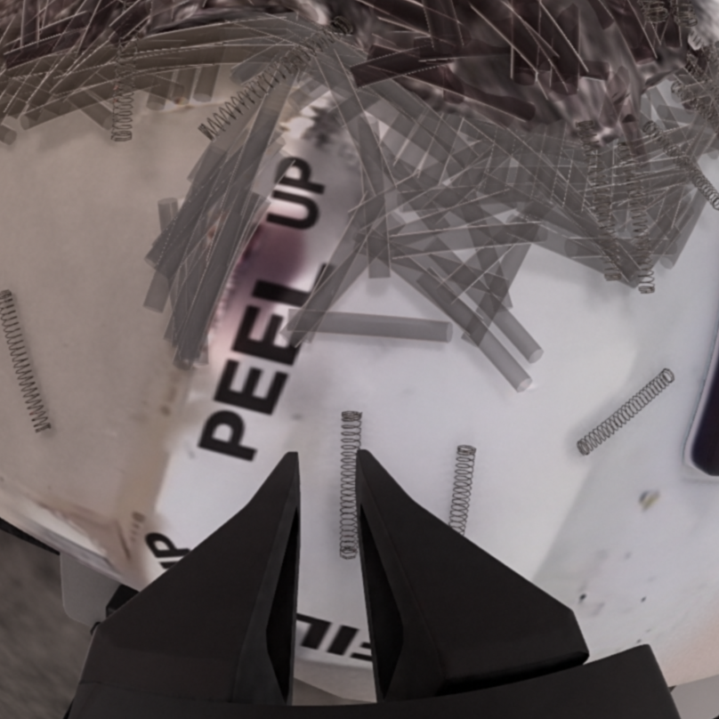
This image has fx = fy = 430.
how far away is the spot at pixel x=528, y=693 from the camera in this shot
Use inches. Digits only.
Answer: 1.3
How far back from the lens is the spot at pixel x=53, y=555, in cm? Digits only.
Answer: 85.3
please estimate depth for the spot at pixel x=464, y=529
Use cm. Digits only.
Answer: 15.3
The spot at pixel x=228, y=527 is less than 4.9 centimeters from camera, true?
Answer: Nope
